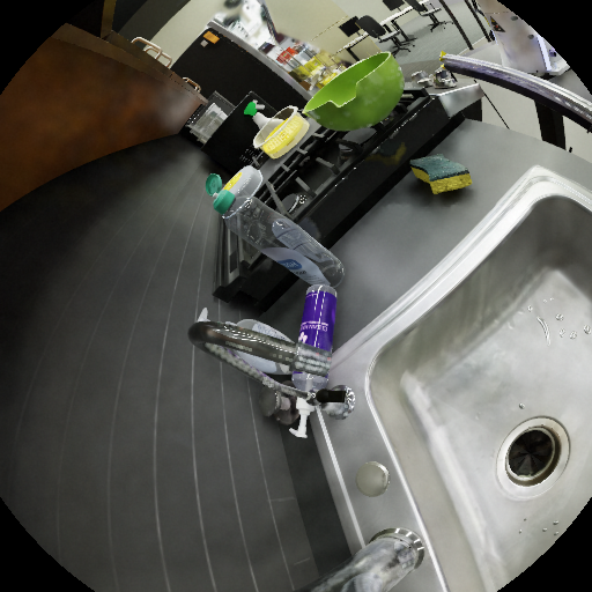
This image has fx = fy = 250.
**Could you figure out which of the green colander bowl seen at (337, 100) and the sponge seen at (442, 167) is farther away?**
the green colander bowl

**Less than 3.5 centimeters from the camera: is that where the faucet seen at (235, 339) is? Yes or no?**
no

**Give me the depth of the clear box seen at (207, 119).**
89.4 centimeters

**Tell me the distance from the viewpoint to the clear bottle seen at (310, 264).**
34.4 centimeters

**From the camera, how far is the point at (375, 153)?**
34.3 centimeters

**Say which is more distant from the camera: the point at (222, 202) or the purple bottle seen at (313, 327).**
the purple bottle seen at (313, 327)

